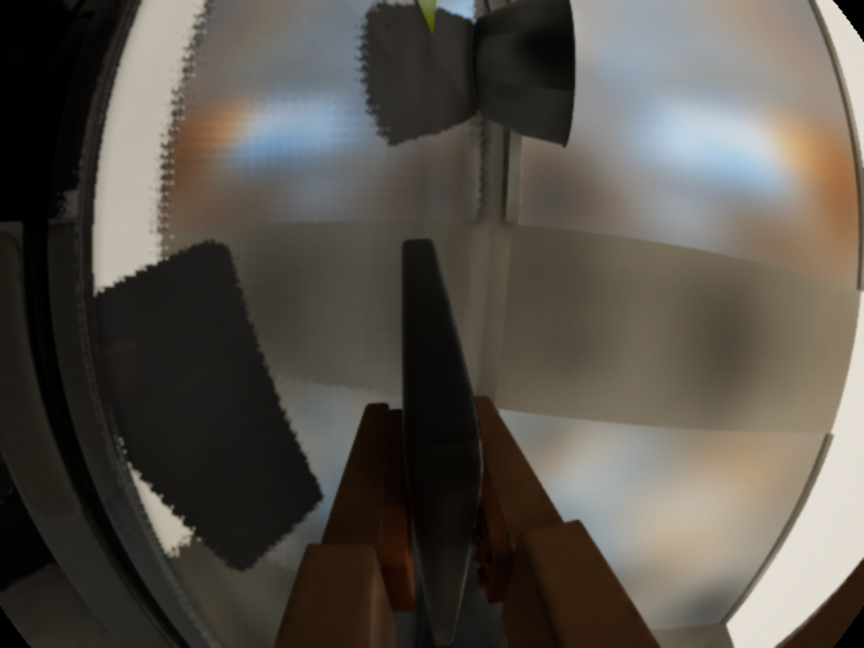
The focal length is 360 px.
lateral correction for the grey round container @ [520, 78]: right
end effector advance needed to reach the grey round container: 12.8 in
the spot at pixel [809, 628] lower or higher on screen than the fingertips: lower
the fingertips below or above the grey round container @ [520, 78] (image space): below
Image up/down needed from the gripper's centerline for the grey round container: up
